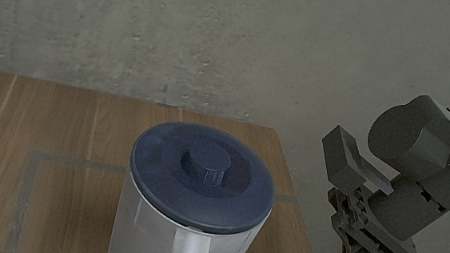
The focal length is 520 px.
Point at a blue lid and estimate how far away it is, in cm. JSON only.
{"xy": [235, 194], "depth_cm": 52.1}
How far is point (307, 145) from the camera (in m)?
1.162
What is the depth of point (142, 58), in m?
1.033
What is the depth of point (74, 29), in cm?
99.5
